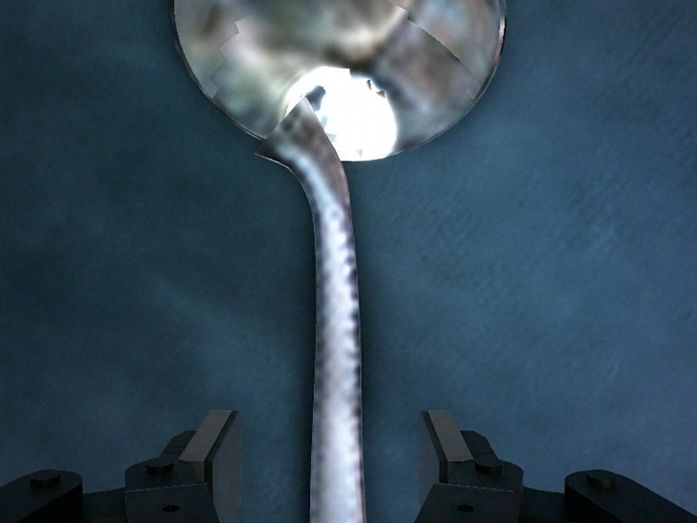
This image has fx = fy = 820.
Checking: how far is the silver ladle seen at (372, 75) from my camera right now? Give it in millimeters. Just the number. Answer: 207
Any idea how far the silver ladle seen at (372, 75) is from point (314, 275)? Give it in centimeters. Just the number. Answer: 5.3
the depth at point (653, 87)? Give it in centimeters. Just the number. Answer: 20.8
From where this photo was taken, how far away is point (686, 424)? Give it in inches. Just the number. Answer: 8.5
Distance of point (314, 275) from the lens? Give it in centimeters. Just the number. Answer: 21.3
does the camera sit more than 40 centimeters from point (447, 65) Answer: no
